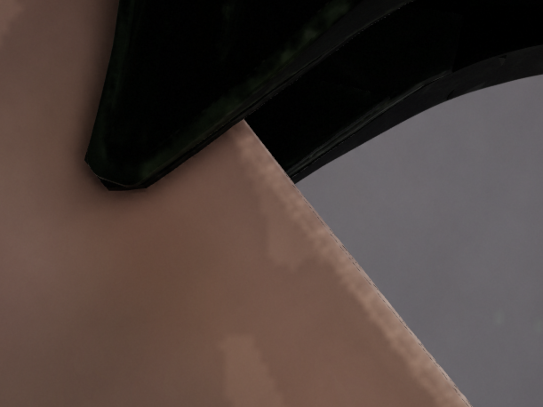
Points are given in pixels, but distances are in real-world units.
What's the straight distance from pixel [215, 182] over to pixel [278, 402]? No need to be exact. Tell me briefly.
Answer:
Somewhere around 2 inches.
Measure the straight-line distance from pixel [200, 209] to pixel [313, 85]. No need to be exact. Tell me briefly.
Answer:
Close to 2 inches.
Is pixel [258, 377] at less than 40 inches from the camera? Yes or no?
Answer:
Yes.
distance camera pixel [215, 182]
No need to be exact. Tell me briefly.
Answer:
It's 20 inches away.
